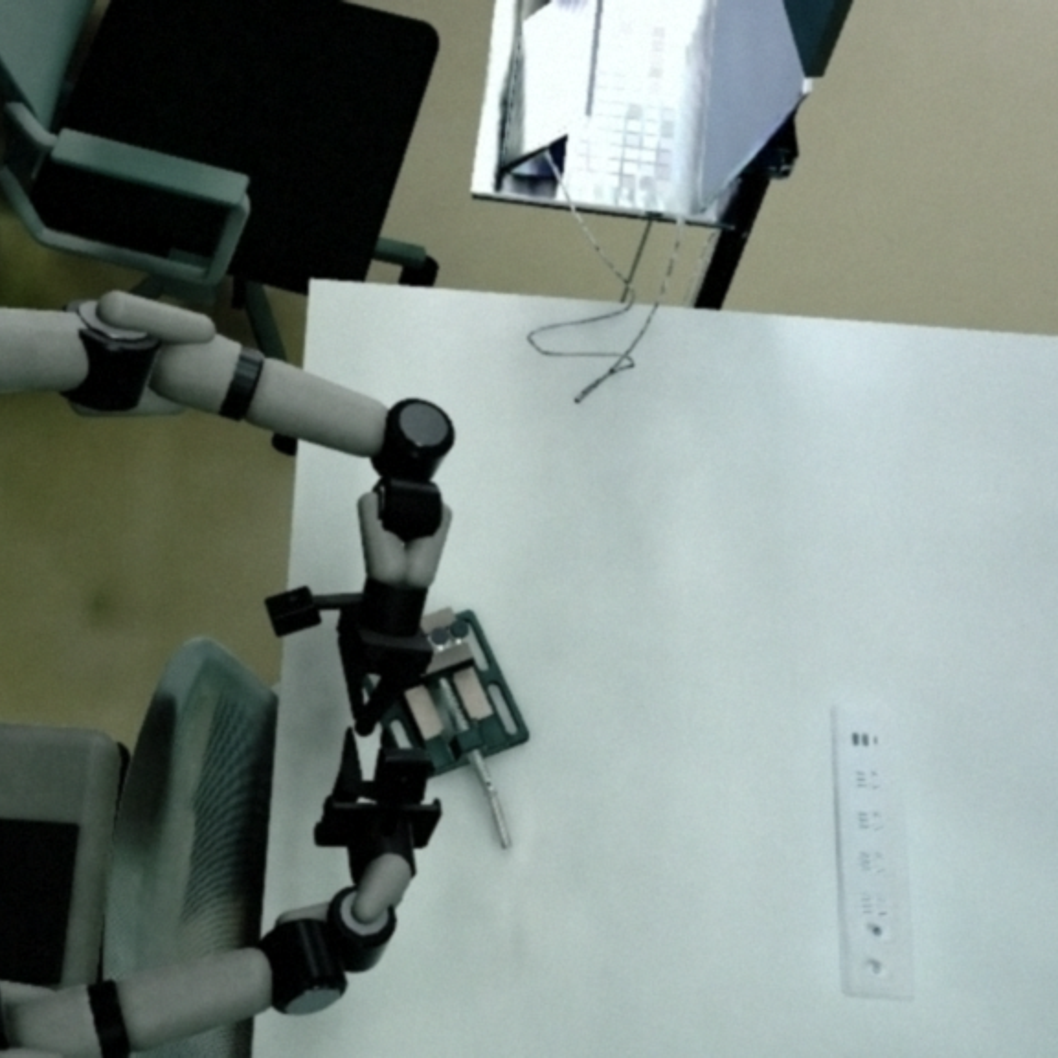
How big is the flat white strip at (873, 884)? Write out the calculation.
Actual size: about 29.2 cm
Edges: (867, 707), (878, 999)
Apparent size = sqrt((878 - 867)^2 + (999 - 707)^2) = 292 px
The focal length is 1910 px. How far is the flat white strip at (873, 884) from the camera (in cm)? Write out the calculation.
Depth = focal length * actual size / apparent size = 1910 * 29.2 / 292 = 191.0 cm
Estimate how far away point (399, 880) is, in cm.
159.9
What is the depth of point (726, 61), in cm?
206.5
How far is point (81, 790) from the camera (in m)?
2.421
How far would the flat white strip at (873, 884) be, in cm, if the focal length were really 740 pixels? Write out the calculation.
Depth = focal length * actual size / apparent size = 740 * 29.2 / 292 = 74.0 cm
